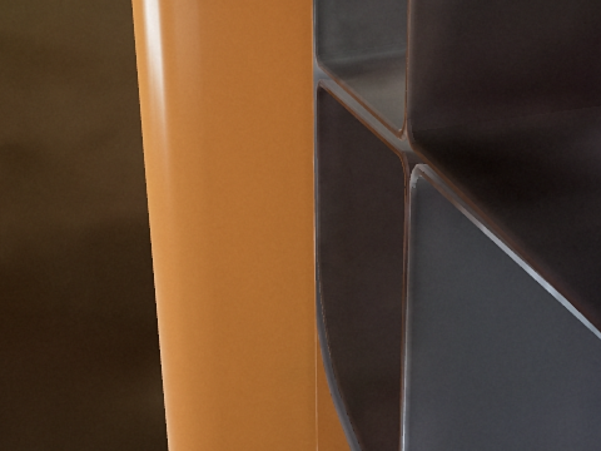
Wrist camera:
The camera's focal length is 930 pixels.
The distance between the lens and the container at (363, 43) is 0.29 m.
Along the camera's viewing axis, pixel (139, 277) is 0.45 m out.
In this photo, of pixel (413, 243) and pixel (478, 196), the one closer to the camera is pixel (478, 196).
